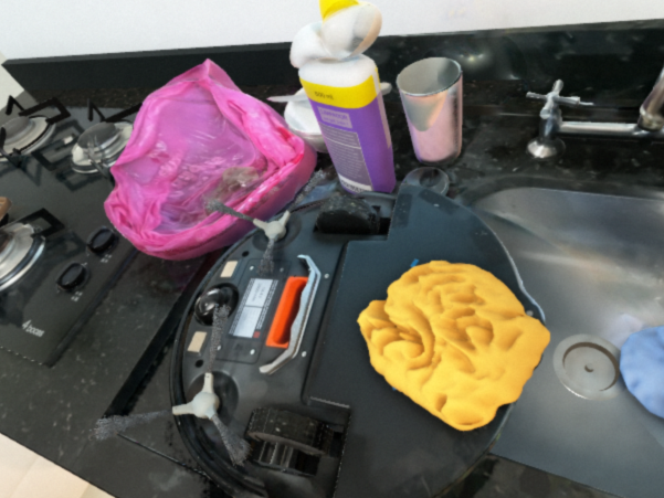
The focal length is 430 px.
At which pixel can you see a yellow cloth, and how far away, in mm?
[461,337], 338 mm

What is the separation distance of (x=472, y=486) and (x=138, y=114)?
573 mm

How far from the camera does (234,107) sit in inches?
23.27

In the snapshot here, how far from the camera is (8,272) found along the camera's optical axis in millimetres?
631

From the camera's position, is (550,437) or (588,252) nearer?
(550,437)

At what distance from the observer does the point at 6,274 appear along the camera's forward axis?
626 millimetres

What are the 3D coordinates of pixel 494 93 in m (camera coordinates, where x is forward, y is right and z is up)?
(0.609, 0.235, 0.225)

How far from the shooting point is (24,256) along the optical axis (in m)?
0.639

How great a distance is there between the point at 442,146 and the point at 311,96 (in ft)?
0.599

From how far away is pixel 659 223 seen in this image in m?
0.503

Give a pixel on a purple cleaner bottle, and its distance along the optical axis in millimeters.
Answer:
(334, 55), 431 millimeters

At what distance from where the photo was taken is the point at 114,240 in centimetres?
62.5

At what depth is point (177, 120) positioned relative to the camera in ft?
2.023

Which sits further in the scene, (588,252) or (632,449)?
(588,252)

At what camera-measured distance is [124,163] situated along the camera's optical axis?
0.604 meters

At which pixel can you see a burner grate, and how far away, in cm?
(104,169), 72.5 cm

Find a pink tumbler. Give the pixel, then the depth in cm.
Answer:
(441, 105), 49.7 cm

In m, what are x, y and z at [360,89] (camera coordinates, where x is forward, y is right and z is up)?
(0.434, 0.030, 0.161)

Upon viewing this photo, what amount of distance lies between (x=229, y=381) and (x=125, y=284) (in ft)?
0.871

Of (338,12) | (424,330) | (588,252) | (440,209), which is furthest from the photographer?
(588,252)

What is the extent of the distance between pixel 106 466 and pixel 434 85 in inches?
22.11
